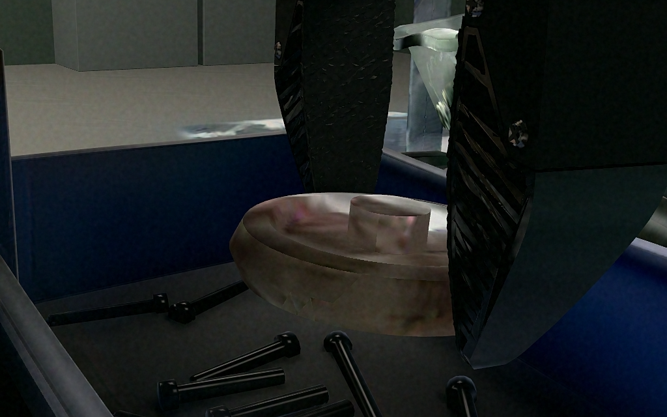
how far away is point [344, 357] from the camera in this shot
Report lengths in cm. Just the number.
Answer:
32.0
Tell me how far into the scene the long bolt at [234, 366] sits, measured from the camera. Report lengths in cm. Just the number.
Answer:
31.1
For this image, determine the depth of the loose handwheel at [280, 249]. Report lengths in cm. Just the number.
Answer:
17.0
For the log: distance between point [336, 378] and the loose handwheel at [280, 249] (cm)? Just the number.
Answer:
15.4
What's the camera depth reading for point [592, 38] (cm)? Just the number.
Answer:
12.0
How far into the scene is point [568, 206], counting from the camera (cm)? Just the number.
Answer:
12.7
